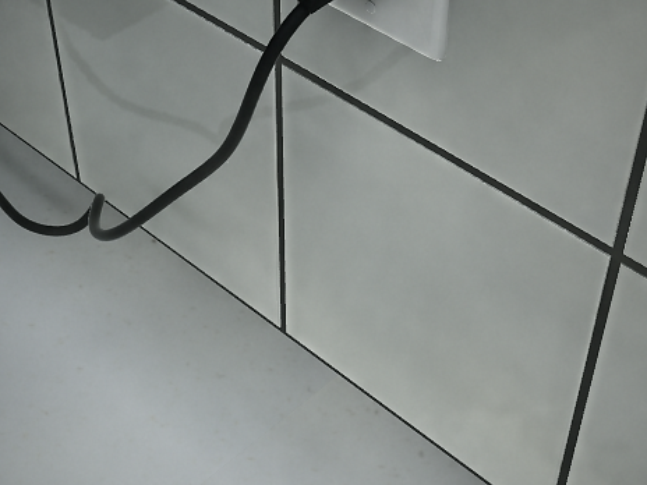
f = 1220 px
The estimated distance from the power cord at (261, 68) to the spot at (508, 248) is 5.5 in.
Of the spot at (31, 211) and the power cord at (261, 68), the one nearer the lens is the power cord at (261, 68).
Going straight from the spot at (31, 211) to the spot at (452, 436) covers 13.3 in.
Looking through the camera, the spot at (594, 290) is about 20.6 in away.
In camera coordinates, the spot at (368, 50) has a depth of 21.7 in.
The picture puts the spot at (452, 436) at a depth of 26.1 in.
